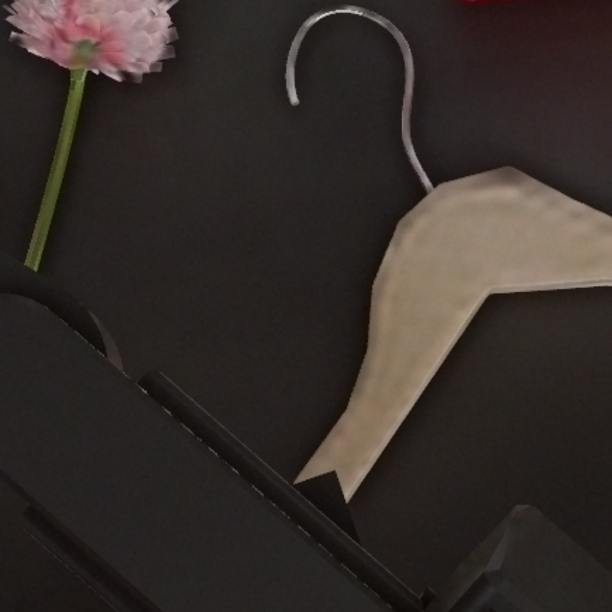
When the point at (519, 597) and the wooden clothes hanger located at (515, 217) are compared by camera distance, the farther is the wooden clothes hanger located at (515, 217).
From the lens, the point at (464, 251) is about 89.8cm away.
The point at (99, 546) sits 62.3cm from the camera.
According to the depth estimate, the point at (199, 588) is 62.3cm from the camera.
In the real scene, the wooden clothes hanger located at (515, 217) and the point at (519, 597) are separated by 31.5cm, point to point.
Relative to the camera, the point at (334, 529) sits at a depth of 63.4cm.
